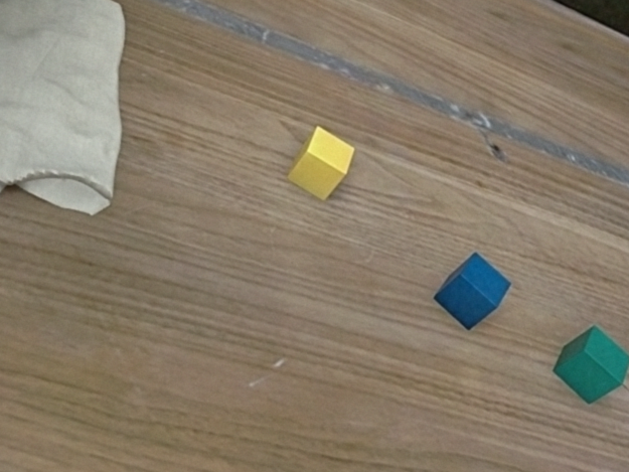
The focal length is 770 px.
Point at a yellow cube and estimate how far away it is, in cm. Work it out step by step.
Pixel: (329, 165)
Edges: (305, 190), (337, 138)
Size in pixels = sqrt((337 - 305)**2 + (190 - 138)**2) = 61 px
Real size ~ 3.4 cm
Depth = focal length * real size / size in pixels = 770 * 3.4 / 61 = 42.9 cm
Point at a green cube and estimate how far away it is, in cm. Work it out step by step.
Pixel: (586, 375)
Edges: (568, 343), (617, 387)
Size in pixels = sqrt((617 - 568)**2 + (387 - 343)**2) = 66 px
Real size ~ 3.5 cm
Depth = focal length * real size / size in pixels = 770 * 3.5 / 66 = 40.8 cm
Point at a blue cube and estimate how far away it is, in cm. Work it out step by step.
Pixel: (468, 285)
Edges: (451, 314), (494, 268)
Size in pixels = sqrt((494 - 451)**2 + (314 - 268)**2) = 63 px
Real size ~ 3.4 cm
Depth = focal length * real size / size in pixels = 770 * 3.4 / 63 = 41.6 cm
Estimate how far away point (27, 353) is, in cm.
29.8
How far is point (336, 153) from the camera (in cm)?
42.4
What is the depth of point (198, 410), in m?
0.31
